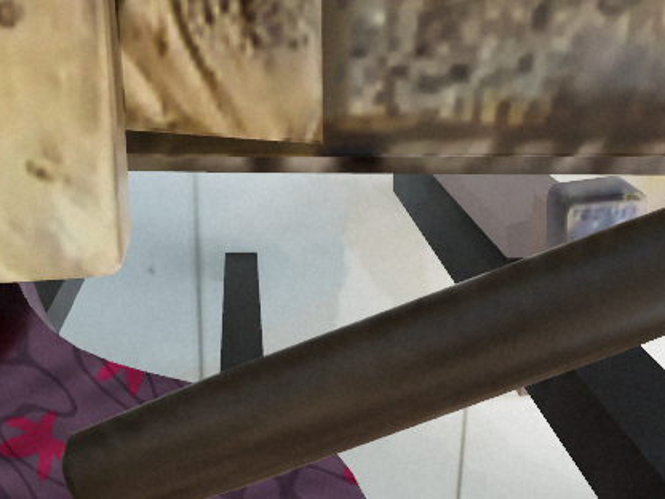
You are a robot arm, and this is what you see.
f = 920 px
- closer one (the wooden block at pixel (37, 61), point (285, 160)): The wooden block at pixel (37, 61)
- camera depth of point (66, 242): 15 cm
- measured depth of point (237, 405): 17 cm
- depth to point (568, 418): 47 cm
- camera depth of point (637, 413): 42 cm
